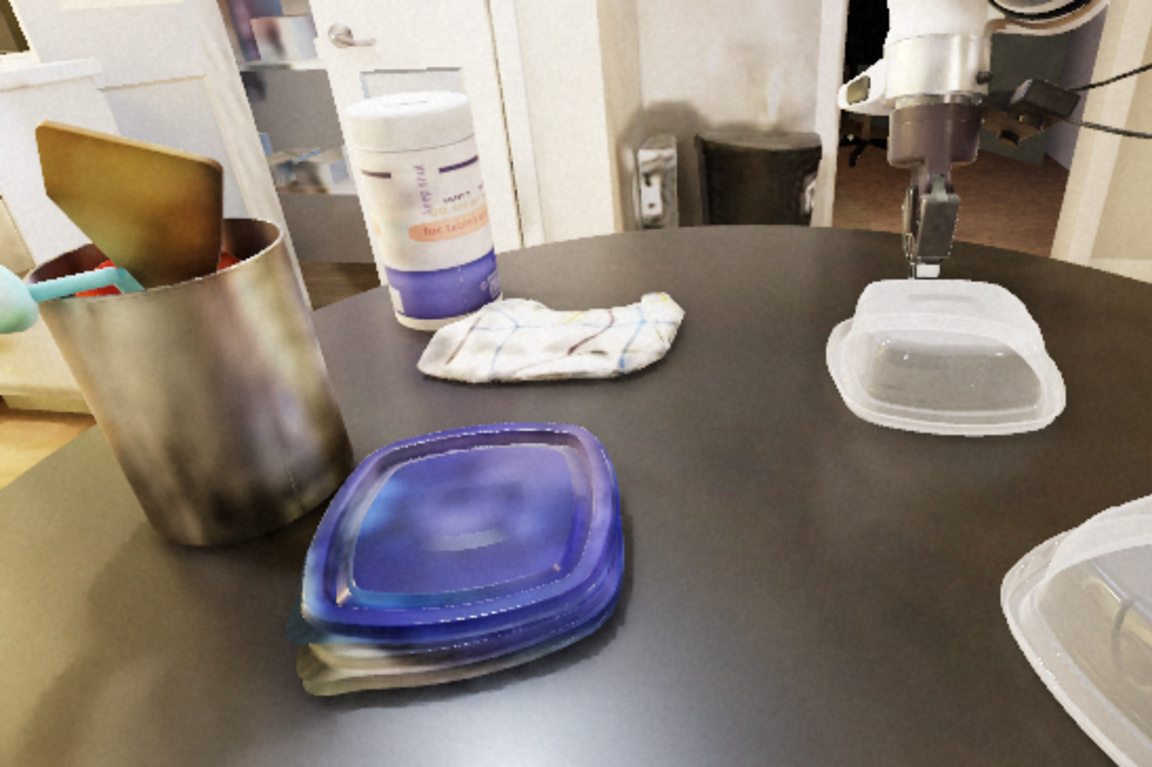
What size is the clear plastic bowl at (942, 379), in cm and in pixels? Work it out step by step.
True span ≈ 17.5 cm
Edges: (826, 357), (1048, 357)
Span in pixels = 1048 - 826 = 222 px
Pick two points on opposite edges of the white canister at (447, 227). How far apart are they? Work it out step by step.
True span ≈ 10.6 cm
Edges: (376, 241), (489, 220)
Span in pixels = √((489 - 376)² + (241 - 220)²) = 115 px
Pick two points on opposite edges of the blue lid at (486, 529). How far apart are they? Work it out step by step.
True span ≈ 17.3 cm
Edges: (309, 549), (619, 515)
Span in pixels = √((619 - 309)² + (549 - 515)²) = 312 px
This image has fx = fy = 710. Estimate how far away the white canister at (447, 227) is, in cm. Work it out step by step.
Distance from the camera = focal length × true span / span in pixels = 710 × 10.6 / 115 = 65.4 cm
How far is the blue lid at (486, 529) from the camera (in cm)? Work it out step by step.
Distance from the camera = focal length × true span / span in pixels = 710 × 17.3 / 312 = 39.4 cm
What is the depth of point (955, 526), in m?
0.431
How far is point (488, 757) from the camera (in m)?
0.318
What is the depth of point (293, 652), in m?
0.372
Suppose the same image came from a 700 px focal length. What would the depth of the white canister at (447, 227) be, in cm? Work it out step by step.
Distance from the camera = focal length × true span / span in pixels = 700 × 10.6 / 115 = 64.5 cm
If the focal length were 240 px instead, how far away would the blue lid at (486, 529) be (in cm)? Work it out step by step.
Distance from the camera = focal length × true span / span in pixels = 240 × 17.3 / 312 = 13.3 cm
